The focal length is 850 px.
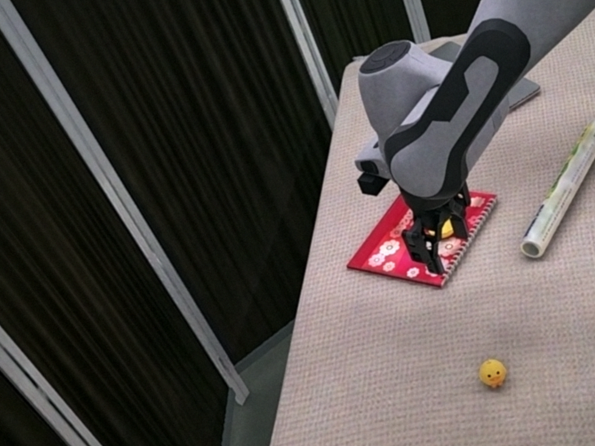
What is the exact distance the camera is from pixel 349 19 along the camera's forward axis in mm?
2174

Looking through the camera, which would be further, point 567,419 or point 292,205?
point 292,205

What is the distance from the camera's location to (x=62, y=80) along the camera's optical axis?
1.712 meters

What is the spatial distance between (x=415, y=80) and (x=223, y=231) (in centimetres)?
112.5

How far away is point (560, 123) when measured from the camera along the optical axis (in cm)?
152.2

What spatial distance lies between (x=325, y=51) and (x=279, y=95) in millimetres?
168

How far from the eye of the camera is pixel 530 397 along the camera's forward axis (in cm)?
112.2

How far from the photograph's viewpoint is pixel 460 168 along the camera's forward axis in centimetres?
92.3

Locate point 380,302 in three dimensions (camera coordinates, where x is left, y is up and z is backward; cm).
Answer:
(-13.2, -12.7, -134.8)

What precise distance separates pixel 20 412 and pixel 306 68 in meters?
1.043

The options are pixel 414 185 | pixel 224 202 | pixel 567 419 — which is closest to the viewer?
pixel 414 185

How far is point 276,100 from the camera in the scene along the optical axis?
2.001 meters

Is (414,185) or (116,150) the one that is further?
(116,150)

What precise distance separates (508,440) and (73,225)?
3.115 feet

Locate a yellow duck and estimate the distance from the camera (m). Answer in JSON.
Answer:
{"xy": [488, 369], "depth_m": 1.136}

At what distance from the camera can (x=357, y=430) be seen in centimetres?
118.1

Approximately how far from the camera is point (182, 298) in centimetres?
205.1

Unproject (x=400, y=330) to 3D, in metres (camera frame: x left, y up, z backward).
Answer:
(-0.157, -0.164, -1.289)
